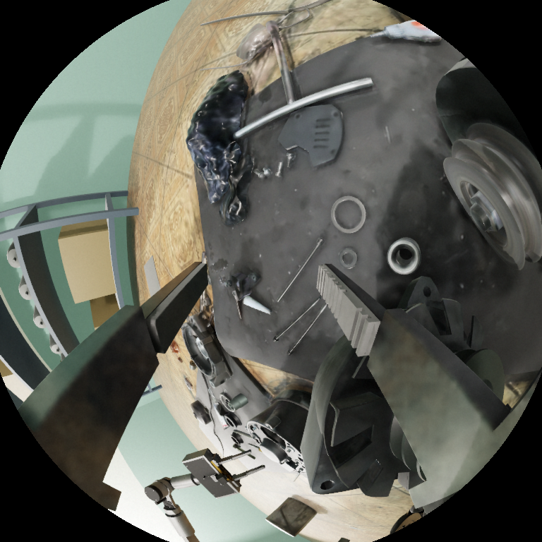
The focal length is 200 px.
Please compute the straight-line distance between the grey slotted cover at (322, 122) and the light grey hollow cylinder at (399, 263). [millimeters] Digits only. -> 159
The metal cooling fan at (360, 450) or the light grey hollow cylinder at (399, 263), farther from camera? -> light grey hollow cylinder
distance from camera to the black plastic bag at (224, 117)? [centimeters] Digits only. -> 22.4
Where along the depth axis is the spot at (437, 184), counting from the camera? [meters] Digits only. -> 0.115
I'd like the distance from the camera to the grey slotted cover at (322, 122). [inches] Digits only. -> 6.4
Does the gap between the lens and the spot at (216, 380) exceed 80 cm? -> No
